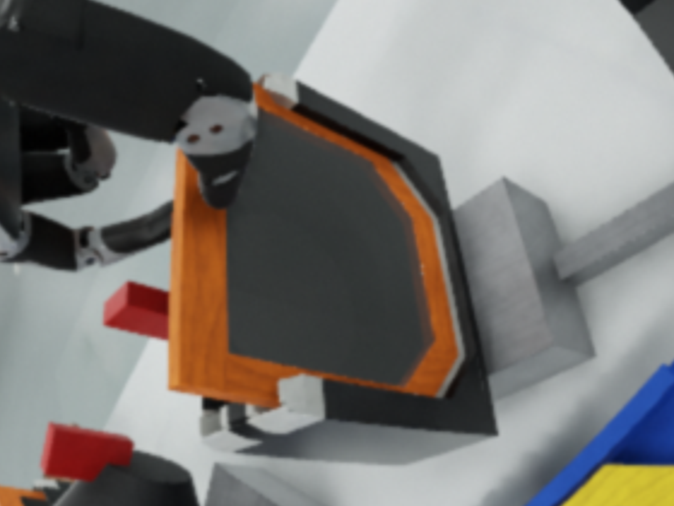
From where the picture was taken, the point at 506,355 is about 25 centimeters away.
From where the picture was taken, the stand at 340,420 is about 19 centimeters away.
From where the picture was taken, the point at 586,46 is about 31 centimeters away.
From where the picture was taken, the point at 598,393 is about 26 centimeters away.
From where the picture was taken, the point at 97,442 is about 30 centimeters away.
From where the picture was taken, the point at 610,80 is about 29 centimeters away.
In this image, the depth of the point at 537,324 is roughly 25 centimeters.
